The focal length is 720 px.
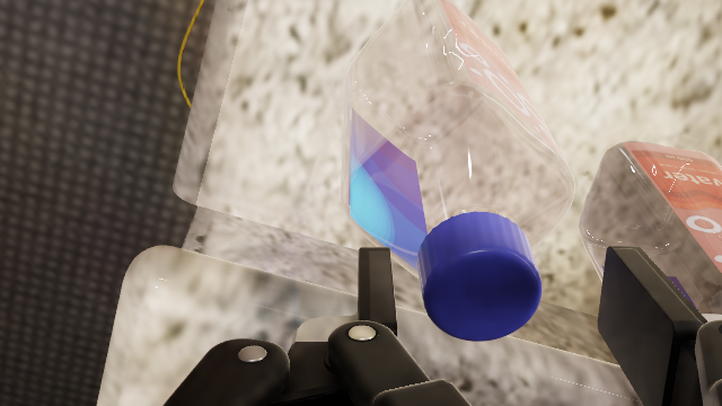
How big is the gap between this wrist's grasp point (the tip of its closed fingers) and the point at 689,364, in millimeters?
53

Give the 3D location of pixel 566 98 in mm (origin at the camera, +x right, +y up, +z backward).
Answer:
(97, 49, -339)

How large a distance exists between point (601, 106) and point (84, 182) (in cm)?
121.5

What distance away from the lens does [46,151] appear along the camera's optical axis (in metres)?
1.34

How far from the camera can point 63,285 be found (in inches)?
58.76

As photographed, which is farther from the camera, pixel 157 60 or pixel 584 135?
pixel 157 60

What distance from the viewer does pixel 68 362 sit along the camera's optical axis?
159.6cm

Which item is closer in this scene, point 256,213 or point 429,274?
point 429,274

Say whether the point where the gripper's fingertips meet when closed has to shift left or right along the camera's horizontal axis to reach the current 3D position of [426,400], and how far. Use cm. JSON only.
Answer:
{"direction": "left", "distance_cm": 2.3}

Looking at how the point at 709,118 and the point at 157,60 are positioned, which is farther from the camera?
the point at 157,60

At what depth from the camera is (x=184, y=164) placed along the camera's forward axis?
1.181 feet

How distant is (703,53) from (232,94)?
0.22 m

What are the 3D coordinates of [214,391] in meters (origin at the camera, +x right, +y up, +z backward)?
(-0.022, -0.028, -0.108)

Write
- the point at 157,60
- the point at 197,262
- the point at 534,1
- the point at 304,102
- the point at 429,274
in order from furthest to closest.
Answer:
the point at 157,60, the point at 304,102, the point at 534,1, the point at 197,262, the point at 429,274

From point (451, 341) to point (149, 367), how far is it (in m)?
0.12

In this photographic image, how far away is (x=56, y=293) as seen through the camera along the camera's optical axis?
1.50m

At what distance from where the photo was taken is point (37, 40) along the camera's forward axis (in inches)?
48.67

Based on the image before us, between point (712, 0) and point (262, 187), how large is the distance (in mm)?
225

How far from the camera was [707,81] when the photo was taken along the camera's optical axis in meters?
0.34

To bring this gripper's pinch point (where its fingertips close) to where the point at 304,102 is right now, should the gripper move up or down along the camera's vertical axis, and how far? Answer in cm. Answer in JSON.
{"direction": "up", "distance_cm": 6.6}

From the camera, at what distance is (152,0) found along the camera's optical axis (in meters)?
1.20

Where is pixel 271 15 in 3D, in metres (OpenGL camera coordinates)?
(-0.040, 0.083, -0.319)

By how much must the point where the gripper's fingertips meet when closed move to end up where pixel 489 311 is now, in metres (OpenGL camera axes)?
(0.000, -0.009, -0.010)

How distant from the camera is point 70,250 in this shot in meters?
1.45

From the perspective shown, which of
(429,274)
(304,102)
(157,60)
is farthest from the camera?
(157,60)

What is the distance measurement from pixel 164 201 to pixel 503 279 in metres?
1.29

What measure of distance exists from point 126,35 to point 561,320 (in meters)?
1.05
